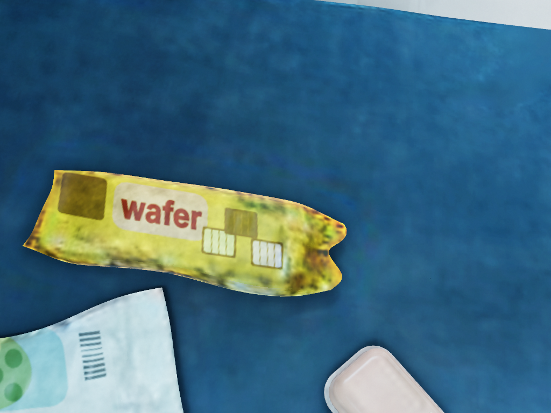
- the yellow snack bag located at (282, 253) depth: 0.386 m.
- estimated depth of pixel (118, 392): 0.353 m.
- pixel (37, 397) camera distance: 0.345 m.
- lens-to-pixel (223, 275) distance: 0.380 m.
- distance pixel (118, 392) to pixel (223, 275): 0.092 m.
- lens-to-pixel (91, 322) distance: 0.375 m.
